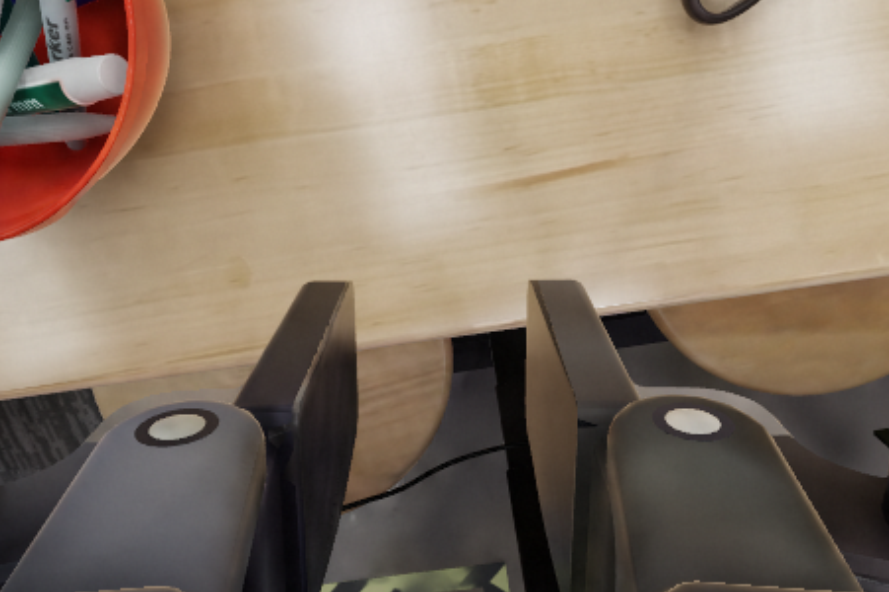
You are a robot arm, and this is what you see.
gripper centering move for the surface at (x=578, y=111) (inches) ... right: 2, then up: 1
gripper centering move for the pale grey-green pen near (x=8, y=60) (inches) ... left: 6, then up: 1
gripper centering move for the thick marker near (x=38, y=93) (inches) ... left: 5, then up: 1
the surface at (x=472, y=255) side relative to gripper (left/right) ... right
